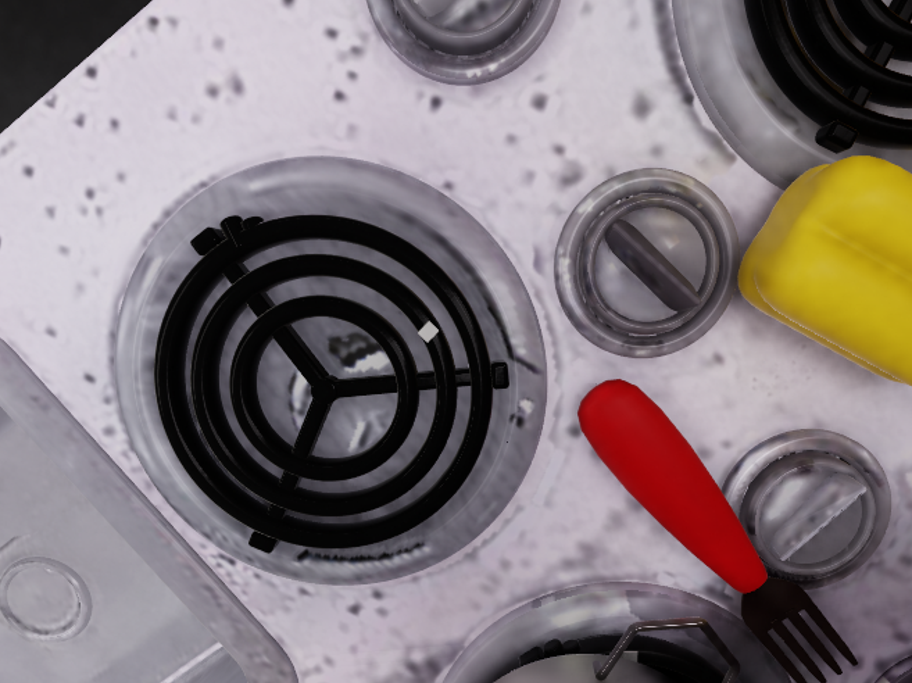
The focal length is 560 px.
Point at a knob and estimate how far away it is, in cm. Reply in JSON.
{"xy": [636, 265], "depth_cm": 16.0}
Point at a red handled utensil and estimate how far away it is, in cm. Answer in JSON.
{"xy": [715, 535], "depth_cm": 17.1}
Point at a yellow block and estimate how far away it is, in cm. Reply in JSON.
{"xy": [882, 251], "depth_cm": 13.4}
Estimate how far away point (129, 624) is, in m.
0.27
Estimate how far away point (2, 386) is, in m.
0.17
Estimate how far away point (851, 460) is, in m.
0.18
